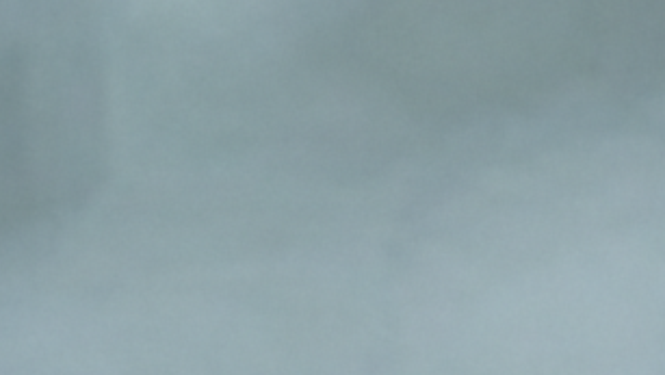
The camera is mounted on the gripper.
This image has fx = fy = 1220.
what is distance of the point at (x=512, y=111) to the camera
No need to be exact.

6 centimetres

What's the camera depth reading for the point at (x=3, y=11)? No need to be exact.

7 centimetres

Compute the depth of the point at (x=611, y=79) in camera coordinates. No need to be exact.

6 centimetres

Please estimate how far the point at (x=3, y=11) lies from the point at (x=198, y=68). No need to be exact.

1 centimetre

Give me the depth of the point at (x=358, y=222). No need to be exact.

6 centimetres

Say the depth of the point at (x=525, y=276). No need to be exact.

6 centimetres

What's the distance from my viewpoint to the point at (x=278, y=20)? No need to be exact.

7 centimetres

